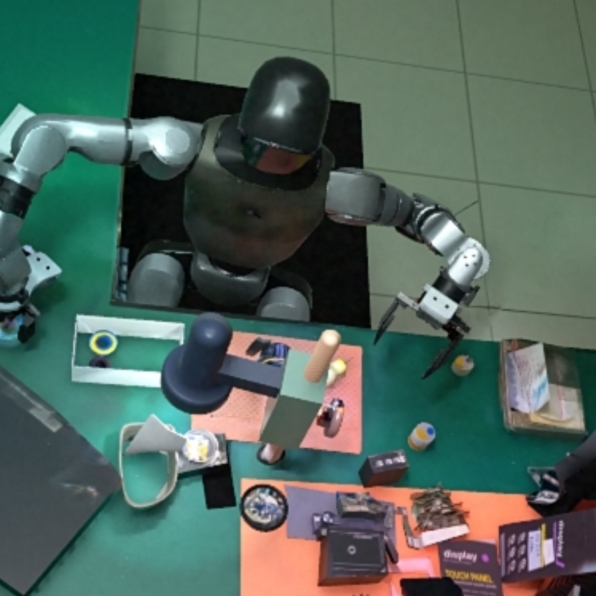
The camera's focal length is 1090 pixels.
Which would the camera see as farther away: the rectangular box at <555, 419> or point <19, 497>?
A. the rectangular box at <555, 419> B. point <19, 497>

A

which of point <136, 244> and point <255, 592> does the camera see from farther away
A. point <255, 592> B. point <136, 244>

B

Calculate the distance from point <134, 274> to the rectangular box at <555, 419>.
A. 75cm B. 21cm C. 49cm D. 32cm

A

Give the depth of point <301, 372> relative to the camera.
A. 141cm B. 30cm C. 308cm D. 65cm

A

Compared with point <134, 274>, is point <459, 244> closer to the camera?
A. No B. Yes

B

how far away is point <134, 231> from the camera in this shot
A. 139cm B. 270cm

B

